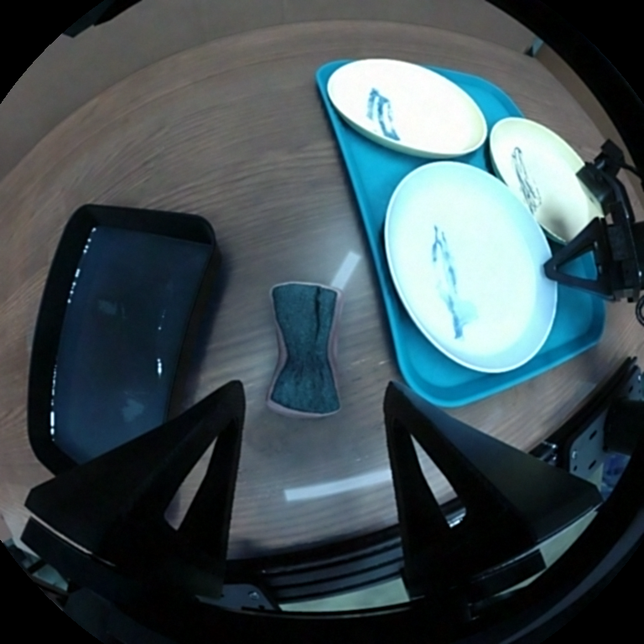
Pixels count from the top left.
far object the white plate at pixel (459, 274) vs the pale yellow plate at pixel (395, 107): the pale yellow plate
depth order the surface at (456, 53) vs the sponge at pixel (298, 385) - farther: the surface at (456, 53)
d(the sponge at pixel (298, 385), the surface at (392, 412)): 3.9 in
the pale yellow plate at pixel (395, 107) → the white plate at pixel (459, 274) length: 8.1 in
the surface at (401, 506) distance from viewpoint: 2.8 in
